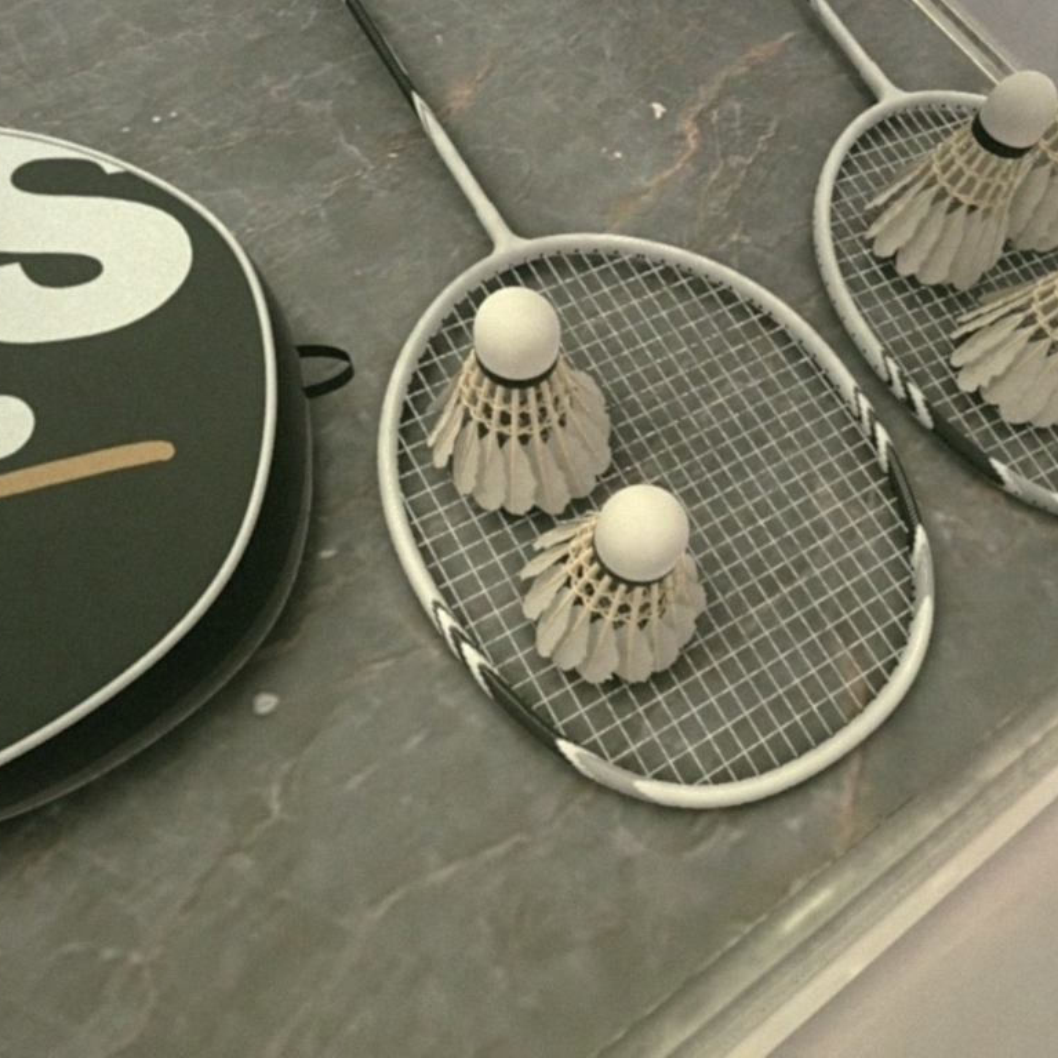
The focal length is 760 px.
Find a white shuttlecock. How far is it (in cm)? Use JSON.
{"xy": [643, 555], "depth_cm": 20.3}
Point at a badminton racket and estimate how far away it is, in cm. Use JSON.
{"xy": [408, 556], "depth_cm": 26.9}
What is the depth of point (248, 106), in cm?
34.7
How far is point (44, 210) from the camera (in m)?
0.260
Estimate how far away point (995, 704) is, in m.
0.290
